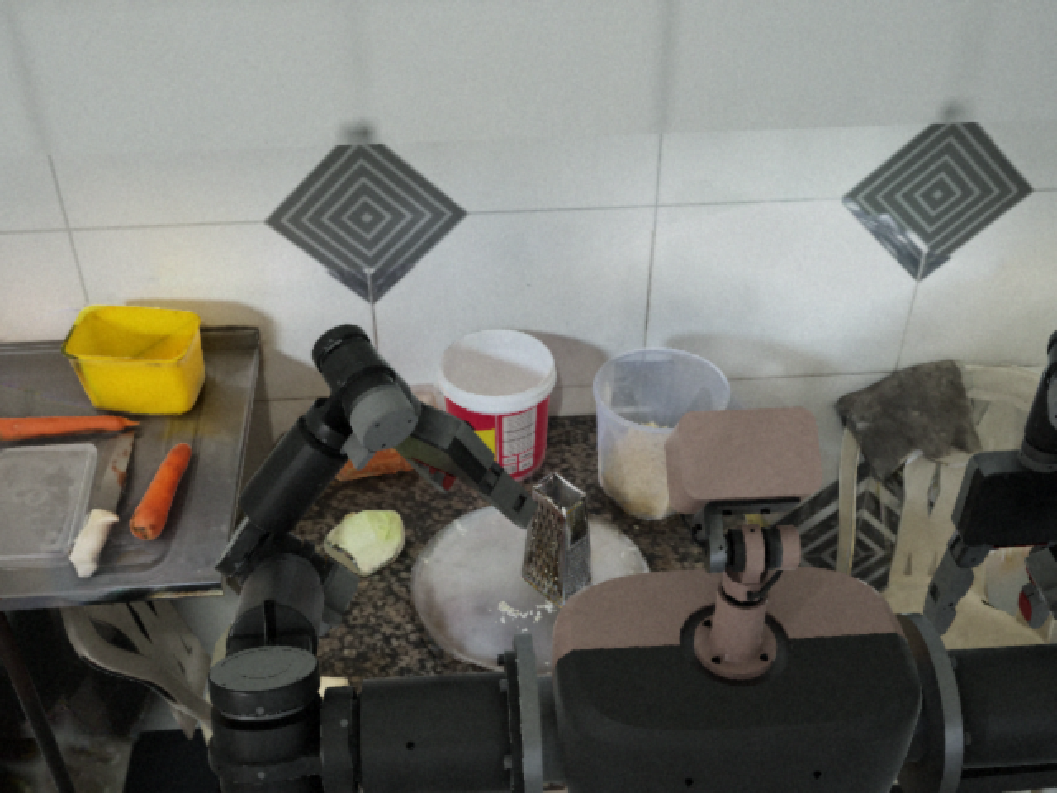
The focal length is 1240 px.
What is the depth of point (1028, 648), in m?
1.09
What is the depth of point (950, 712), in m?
1.01
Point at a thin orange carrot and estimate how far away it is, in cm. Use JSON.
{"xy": [73, 427], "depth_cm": 179.0}
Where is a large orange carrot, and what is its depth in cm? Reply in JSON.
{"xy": [154, 501], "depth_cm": 164.2}
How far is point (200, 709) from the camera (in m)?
1.87
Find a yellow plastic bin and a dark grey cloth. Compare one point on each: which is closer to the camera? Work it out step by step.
Yellow plastic bin: pixel (141, 352), depth ≈ 190.3 cm
Dark grey cloth: pixel (910, 425), depth ≈ 212.7 cm
Compare the depths: 190.3 < 212.7
Closer: yellow plastic bin
